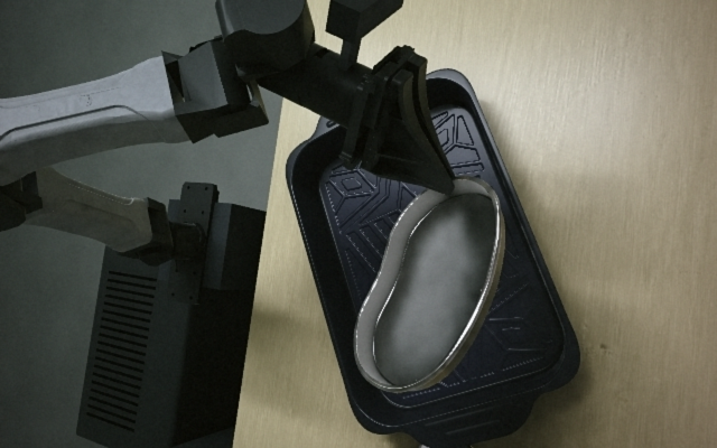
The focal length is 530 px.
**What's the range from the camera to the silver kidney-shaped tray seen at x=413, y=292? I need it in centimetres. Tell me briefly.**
46.8 cm, roughly.

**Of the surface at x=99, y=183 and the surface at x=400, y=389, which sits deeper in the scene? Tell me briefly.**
The surface at x=99, y=183 is further away.

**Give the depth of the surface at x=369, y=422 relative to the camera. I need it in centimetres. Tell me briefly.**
Looks like 63.5 cm.

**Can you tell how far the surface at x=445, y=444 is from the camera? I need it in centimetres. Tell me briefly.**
About 59.1 cm.

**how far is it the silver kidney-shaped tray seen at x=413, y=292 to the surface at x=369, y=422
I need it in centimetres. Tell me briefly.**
Looks like 24.8 cm.

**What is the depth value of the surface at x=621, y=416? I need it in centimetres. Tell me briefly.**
About 56.8 cm.

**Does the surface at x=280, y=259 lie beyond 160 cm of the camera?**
nope

